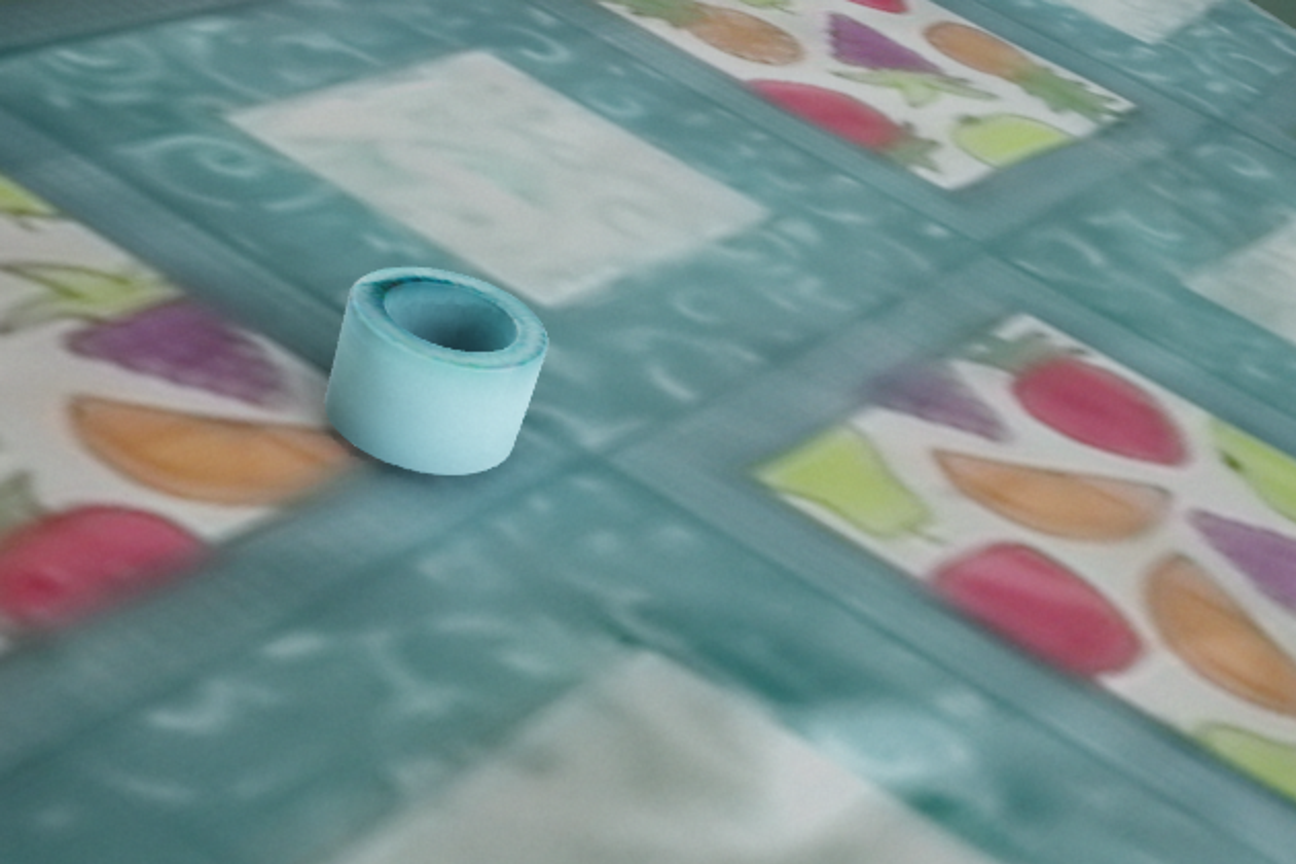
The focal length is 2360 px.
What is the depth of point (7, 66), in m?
0.301
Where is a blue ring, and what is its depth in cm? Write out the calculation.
Pixel: (418, 391)
Opposite edges: (337, 347), (530, 395)
Size in the image = sqrt((530 - 337)^2 + (395 - 347)^2) = 199 px
Actual size ≈ 2.1 cm
Distance from the camera = focal length * actual size / size in the image = 2360 * 2.1 / 199 = 24.9 cm
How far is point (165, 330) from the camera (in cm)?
26.1
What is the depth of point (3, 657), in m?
0.207
